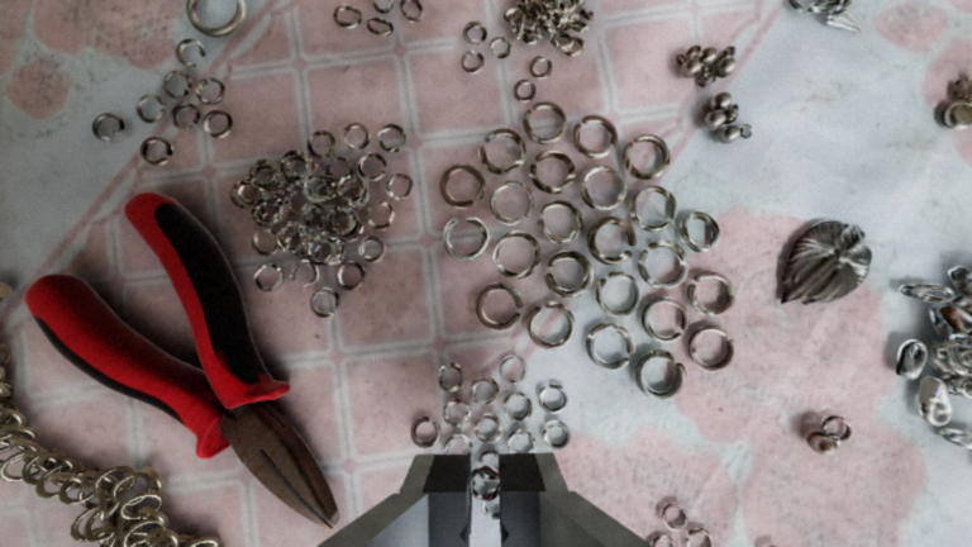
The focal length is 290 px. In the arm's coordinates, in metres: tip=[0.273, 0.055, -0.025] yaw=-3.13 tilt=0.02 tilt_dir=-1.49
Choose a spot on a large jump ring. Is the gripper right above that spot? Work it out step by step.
Large jump ring: pixel (553, 289)
Spot straight below the gripper: (486, 443)
Error right in the image ≈ 0.024 m
Error up in the image ≈ 0.051 m
Image right, in the arm's axes = (cos(yaw), sin(yaw)) = (cos(-3.13), sin(-3.13)) = (-1.000, -0.012)
Image up, in the arm's axes = (-sin(yaw), cos(yaw)) = (0.012, -1.000)
Move = error right · image right + error up · image up = 0.024 · (-1.000, -0.012) + 0.051 · (0.012, -1.000) = (-0.023, -0.051) m
Target = tip + move = (0.273, 0.055) + (-0.023, -0.051) = (0.250, 0.004) m
Length of the move = √((-0.023)² + (-0.051)²) = 0.056 m
Lined up (within 0.02 m)? 0.056 ≥ 0.02, so no
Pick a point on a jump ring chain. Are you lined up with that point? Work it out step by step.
Jump ring chain: pixel (82, 479)
Spot straight below the gripper: (486, 443)
Error right in the image ≈ -0.130 m
Error up in the image ≈ -0.007 m
Image right, in the arm's axes = (cos(yaw), sin(yaw)) = (cos(-3.13), sin(-3.13)) = (-1.000, -0.012)
Image up, in the arm's axes = (-sin(yaw), cos(yaw)) = (0.012, -1.000)
Move = error right · image right + error up · image up = -0.130 · (-1.000, -0.012) + (-0.007) · (0.012, -1.000) = (0.130, 0.009) m
Target = tip + move = (0.273, 0.055) + (0.130, 0.009) = (0.403, 0.064) m
Length of the move = √(0.130² + 0.009²) = 0.130 m
Lined up (within 0.02 m)? 0.130 ≥ 0.02, so no
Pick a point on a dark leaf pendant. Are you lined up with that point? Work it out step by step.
Dark leaf pendant: pixel (828, 261)
Spot straight below the gripper: (486, 443)
Error right in the image ≈ 0.115 m
Error up in the image ≈ 0.059 m
Image right, in the arm's axes = (cos(yaw), sin(yaw)) = (cos(-3.13), sin(-3.13)) = (-1.000, -0.012)
Image up, in the arm's axes = (-sin(yaw), cos(yaw)) = (0.012, -1.000)
Move = error right · image right + error up · image up = 0.115 · (-1.000, -0.012) + 0.059 · (0.012, -1.000) = (-0.114, -0.060) m
Target = tip + move = (0.273, 0.055) + (-0.114, -0.060) = (0.159, -0.005) m
Length of the move = √((-0.114)² + (-0.060)²) = 0.129 m
Lined up (within 0.02 m)? 0.129 ≥ 0.02, so no
